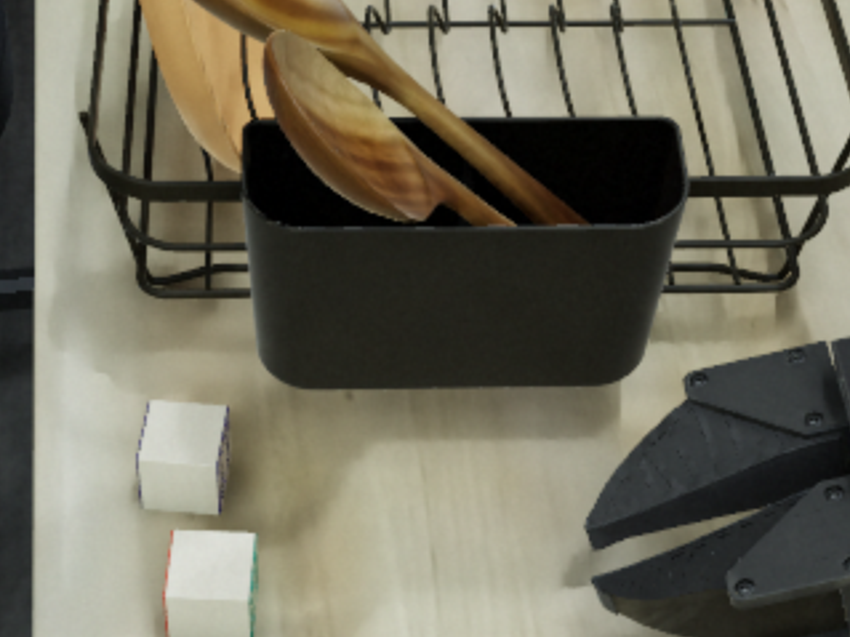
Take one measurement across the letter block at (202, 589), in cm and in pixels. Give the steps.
True size ≈ 3.2 cm
Endpoints: (165, 589), (258, 589)
Apparent size = 258 - 165 = 93 px
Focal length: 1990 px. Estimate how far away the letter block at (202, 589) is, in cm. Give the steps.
Depth = focal length × true size / apparent size = 1990 × 3.2 / 93 = 68.5 cm
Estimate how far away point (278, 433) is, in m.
0.770
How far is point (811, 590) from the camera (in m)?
0.627
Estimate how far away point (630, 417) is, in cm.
78.2
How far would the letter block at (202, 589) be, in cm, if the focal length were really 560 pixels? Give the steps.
Depth = focal length × true size / apparent size = 560 × 3.2 / 93 = 19.3 cm
